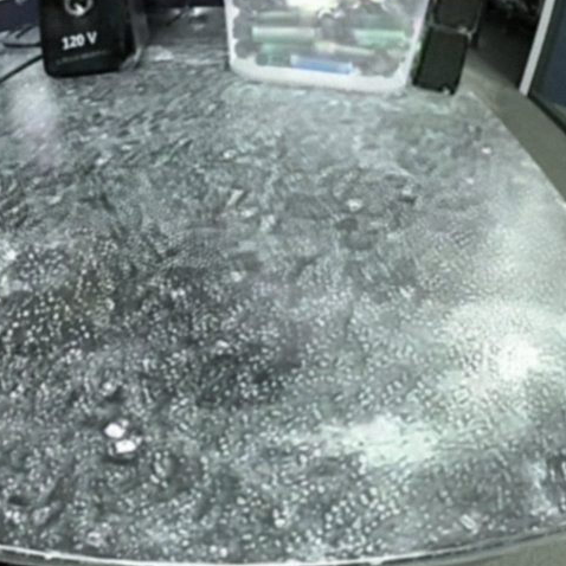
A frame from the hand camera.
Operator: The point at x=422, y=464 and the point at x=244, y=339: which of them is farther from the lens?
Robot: the point at x=244, y=339
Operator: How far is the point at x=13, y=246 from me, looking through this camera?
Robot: about 7.7 in
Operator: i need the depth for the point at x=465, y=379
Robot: about 6.4 in
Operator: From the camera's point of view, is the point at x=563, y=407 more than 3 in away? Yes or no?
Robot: yes
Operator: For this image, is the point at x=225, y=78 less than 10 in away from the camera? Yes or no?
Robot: no
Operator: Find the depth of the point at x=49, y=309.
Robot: about 6.7 in
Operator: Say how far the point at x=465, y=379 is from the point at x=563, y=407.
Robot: about 1.8 in
